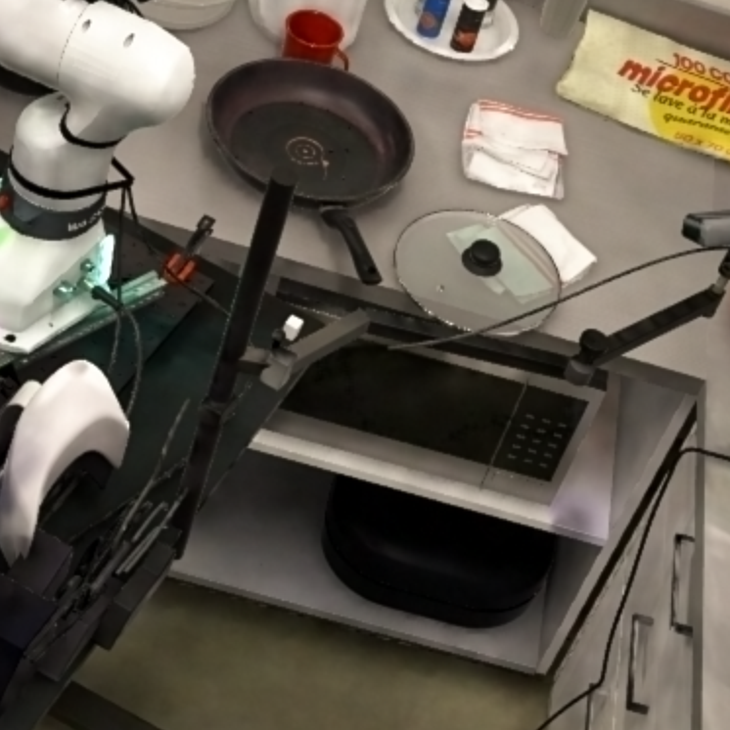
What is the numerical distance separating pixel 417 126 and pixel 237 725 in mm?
1061

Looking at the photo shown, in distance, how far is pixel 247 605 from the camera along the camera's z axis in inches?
131.62

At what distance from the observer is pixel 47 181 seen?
2.113 m

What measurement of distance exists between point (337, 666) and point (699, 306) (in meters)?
1.327

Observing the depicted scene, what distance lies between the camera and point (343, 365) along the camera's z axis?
2822 mm

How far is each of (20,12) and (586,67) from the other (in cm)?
132.6

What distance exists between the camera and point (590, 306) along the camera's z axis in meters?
2.715

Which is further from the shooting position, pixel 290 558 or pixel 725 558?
pixel 290 558

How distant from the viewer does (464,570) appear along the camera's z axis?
3160 mm

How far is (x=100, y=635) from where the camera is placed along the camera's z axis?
1986 mm

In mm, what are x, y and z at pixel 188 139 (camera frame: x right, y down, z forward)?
(-257, -329, 2751)

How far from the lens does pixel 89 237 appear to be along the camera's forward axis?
219.6cm

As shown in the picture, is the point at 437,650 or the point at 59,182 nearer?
the point at 59,182

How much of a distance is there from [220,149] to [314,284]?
0.783 feet

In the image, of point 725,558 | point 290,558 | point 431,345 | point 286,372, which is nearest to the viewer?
point 286,372

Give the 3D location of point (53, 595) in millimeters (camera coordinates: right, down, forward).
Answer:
(-335, 249, 2020)

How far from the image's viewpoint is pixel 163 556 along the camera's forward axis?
2038 mm
